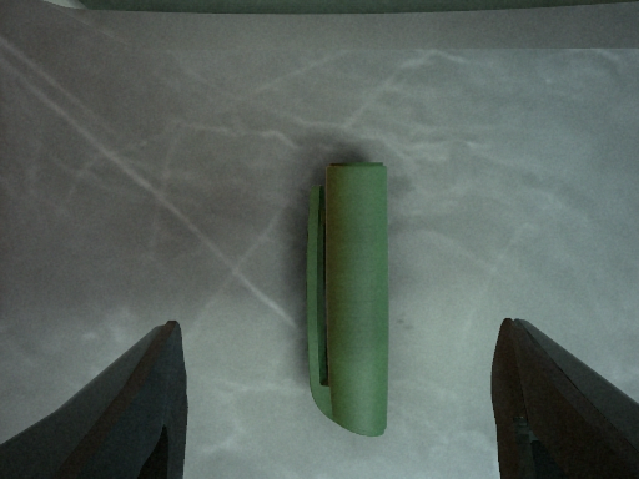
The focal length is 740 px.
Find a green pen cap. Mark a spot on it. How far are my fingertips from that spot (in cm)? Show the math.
Where the fingertips would meet: at (341, 363), depth ≈ 11.5 cm
Green pen cap: at (358, 245), depth ≈ 15.3 cm
Forward = object depth − fingertip depth = 15.3 − 11.5 = 3.8 cm
Right of the fingertips ≈ 0.5 cm
Down from the fingertips ≈ -1.8 cm
Total distance = √(forward² + right² + down²) = √(3.8² + 0.5² + (-1.8)²) = 4.2 cm
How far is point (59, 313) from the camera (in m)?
0.169
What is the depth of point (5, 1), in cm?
16.2
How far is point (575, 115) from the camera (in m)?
0.165
